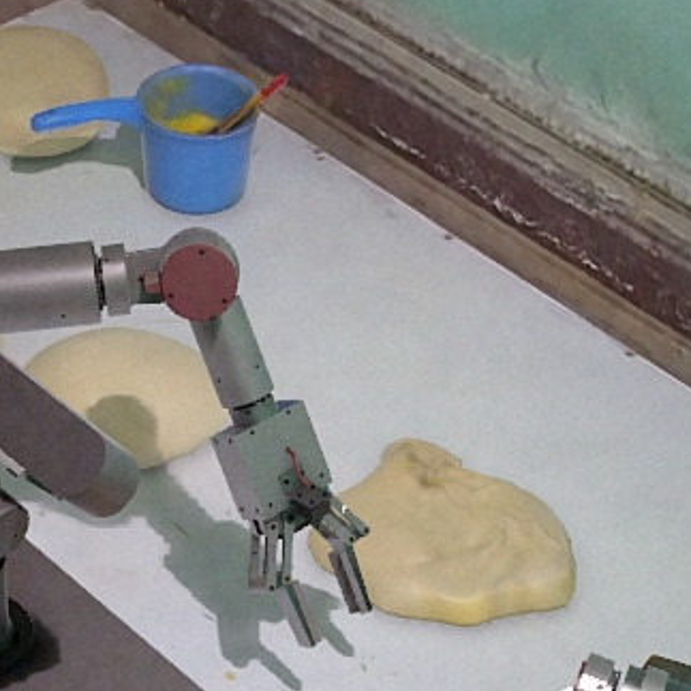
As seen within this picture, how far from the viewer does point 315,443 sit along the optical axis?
2.155m

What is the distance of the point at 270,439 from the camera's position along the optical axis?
6.978 ft

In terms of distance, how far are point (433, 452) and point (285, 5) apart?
0.674 m

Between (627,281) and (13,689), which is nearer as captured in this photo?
(13,689)

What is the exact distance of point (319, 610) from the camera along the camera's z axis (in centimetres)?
231.2

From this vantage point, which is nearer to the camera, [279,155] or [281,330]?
[281,330]

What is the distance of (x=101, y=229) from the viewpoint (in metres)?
2.754

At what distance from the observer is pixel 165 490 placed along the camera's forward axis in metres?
2.427

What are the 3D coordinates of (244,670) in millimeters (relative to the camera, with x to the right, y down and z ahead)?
(-94, 303, 2247)

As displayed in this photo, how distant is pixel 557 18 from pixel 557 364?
0.371 meters

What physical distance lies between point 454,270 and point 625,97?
32.1 cm

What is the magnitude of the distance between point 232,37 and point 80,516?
80.5 centimetres

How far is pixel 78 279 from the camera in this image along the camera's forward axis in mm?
2033

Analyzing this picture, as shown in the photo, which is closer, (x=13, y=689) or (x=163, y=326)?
(x=13, y=689)

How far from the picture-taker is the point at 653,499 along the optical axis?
8.072 feet

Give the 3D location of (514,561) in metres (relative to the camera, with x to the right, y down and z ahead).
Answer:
(0.162, 0.208, 2.331)

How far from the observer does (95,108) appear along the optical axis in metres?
2.713
